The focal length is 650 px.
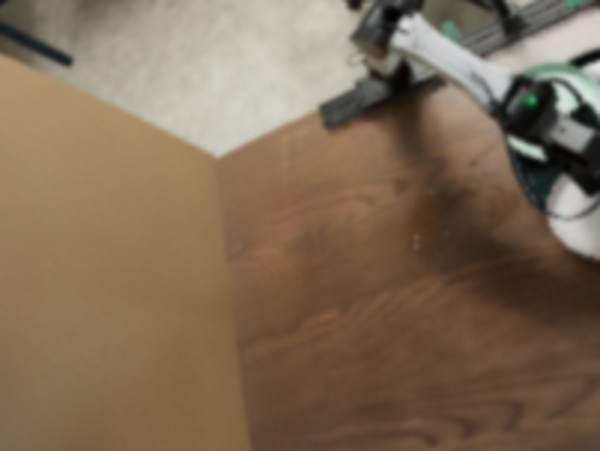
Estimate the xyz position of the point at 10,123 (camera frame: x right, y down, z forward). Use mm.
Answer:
(-492, -174, 1071)

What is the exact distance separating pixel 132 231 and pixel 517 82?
29.95 inches

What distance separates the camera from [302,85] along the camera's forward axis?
2434mm

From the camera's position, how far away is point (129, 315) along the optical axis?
119.5 centimetres

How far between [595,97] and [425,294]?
0.48m

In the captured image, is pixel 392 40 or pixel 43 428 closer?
pixel 392 40

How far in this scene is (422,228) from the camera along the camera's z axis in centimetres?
130.5

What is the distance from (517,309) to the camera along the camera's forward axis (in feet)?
3.90

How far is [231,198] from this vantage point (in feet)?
5.12

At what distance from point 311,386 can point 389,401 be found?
169mm

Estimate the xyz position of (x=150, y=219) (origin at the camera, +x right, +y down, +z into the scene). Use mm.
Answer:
(-307, -17, 1322)

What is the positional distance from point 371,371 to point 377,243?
25.0cm

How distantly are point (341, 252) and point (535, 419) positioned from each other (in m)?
0.47

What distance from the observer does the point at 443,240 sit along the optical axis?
1.28 metres

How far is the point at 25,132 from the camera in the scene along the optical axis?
109.4 centimetres

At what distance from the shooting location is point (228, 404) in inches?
54.39

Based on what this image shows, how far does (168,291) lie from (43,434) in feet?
1.28

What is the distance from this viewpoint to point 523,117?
35.39 inches

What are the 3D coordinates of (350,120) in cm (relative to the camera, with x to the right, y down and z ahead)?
(11.2, -23.8, 143.4)
